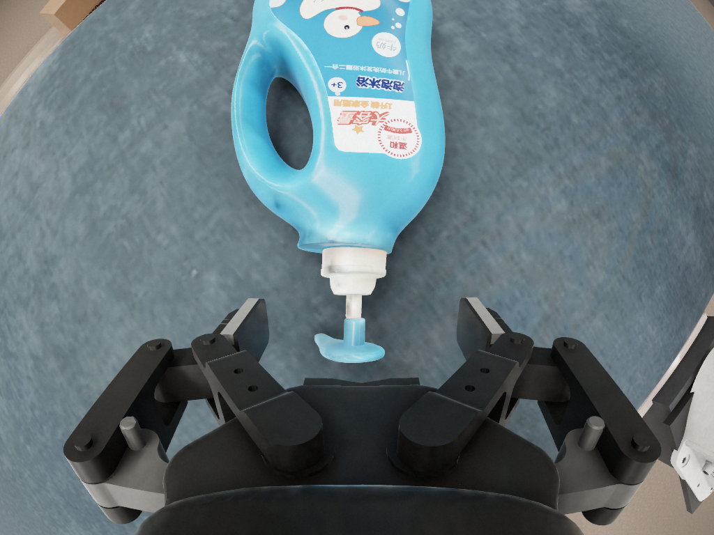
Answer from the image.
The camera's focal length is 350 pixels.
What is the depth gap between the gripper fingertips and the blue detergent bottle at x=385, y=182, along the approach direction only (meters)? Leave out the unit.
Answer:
0.035
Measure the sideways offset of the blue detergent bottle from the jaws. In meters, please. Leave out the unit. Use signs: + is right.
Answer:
+0.012
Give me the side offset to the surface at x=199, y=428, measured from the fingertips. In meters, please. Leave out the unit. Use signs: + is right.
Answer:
-0.127
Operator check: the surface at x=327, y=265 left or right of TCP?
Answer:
left
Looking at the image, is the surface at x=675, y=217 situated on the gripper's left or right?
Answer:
right
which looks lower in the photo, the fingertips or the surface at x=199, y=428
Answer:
the surface at x=199, y=428
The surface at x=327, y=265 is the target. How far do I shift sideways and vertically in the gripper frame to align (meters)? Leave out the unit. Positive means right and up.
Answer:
(-0.019, +0.013)
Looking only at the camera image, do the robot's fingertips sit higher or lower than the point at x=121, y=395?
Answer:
higher
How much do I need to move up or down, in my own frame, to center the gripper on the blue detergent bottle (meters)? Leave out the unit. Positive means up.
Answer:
+0.056
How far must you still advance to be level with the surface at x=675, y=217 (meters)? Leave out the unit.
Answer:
0.106
